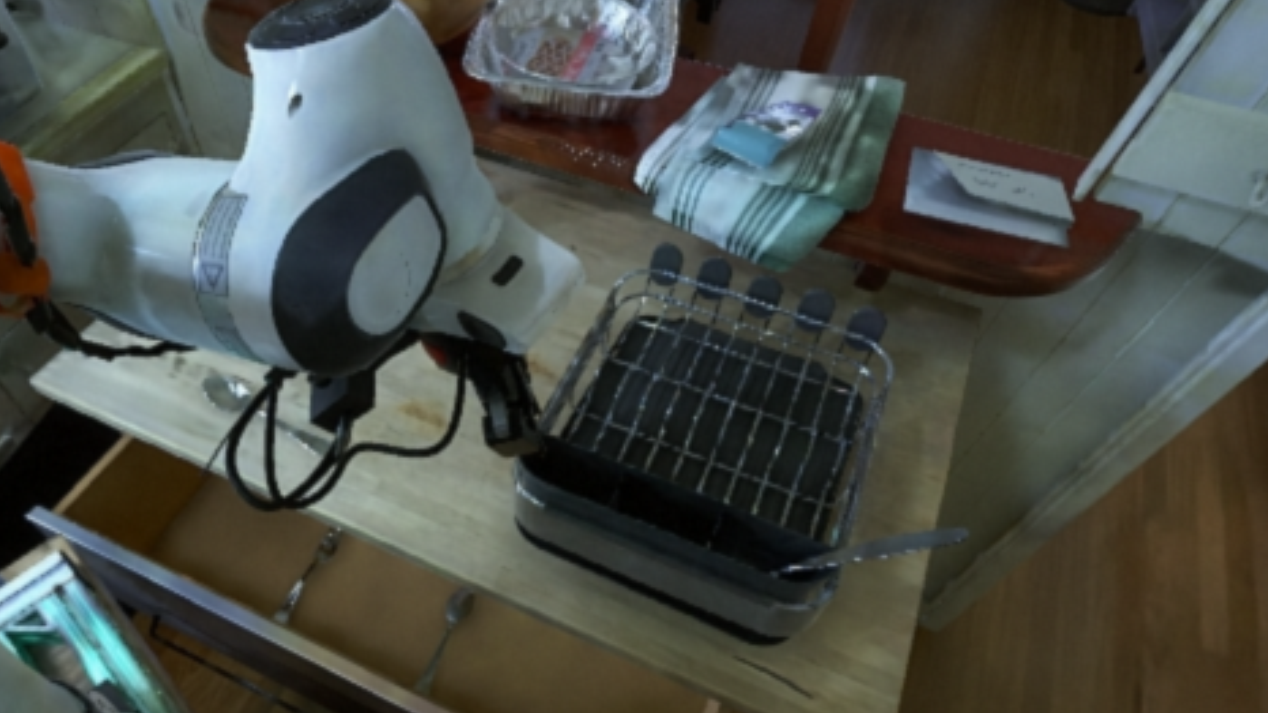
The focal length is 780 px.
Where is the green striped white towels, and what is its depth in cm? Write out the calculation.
Position in the image: (779, 232)
Edges: (677, 122), (875, 188)
Size in pixels = √((875 - 677)² + (188 - 122)²) = 209 px
True size ≈ 26.4 cm
Distance = focal length × true size / size in pixels = 780 × 26.4 / 209 = 98.5 cm
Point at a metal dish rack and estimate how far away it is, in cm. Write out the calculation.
Position in the image: (814, 306)
Edges: (593, 322), (875, 435)
Size in pixels = √((875 - 593)² + (435 - 322)²) = 304 px
True size ≈ 33.7 cm
Distance = focal length × true size / size in pixels = 780 × 33.7 / 304 = 86.5 cm
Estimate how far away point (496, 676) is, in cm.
100.0
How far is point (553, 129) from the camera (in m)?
1.032
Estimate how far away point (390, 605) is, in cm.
105.4
